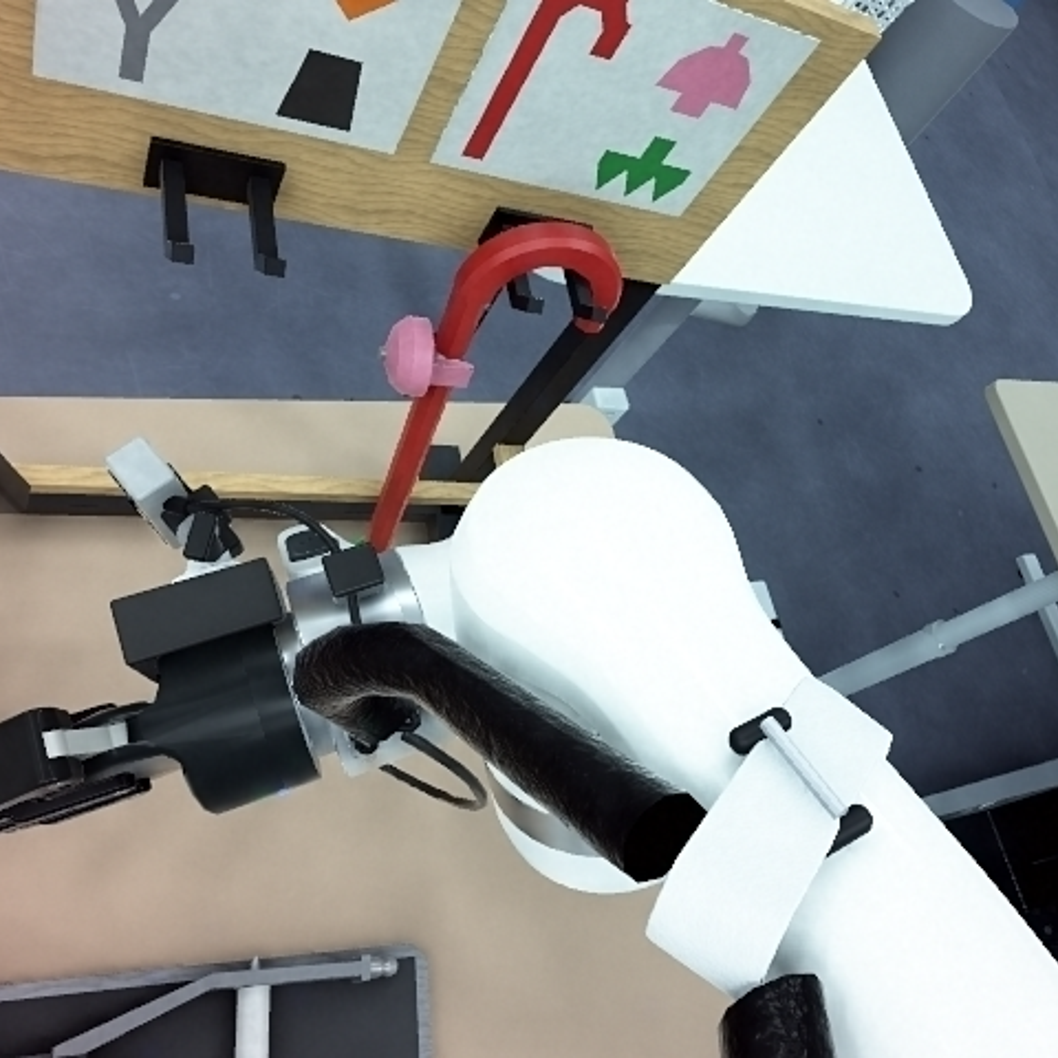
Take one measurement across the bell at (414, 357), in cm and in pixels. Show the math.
Real size: about 3.7 cm
Edge pixels: (390, 331), (441, 385)
Size in the image = sqrt((441 - 390)^2 + (385 - 331)^2) = 74 px
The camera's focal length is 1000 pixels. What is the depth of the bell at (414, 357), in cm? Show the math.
Depth = focal length * real size / size in the image = 1000 * 3.7 / 74 = 50.0 cm
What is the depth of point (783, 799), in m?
0.239
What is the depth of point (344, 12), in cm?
36.2
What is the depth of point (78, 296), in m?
1.711
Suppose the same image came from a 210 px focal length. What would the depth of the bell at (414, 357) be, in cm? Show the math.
Depth = focal length * real size / size in the image = 210 * 3.7 / 74 = 10.5 cm
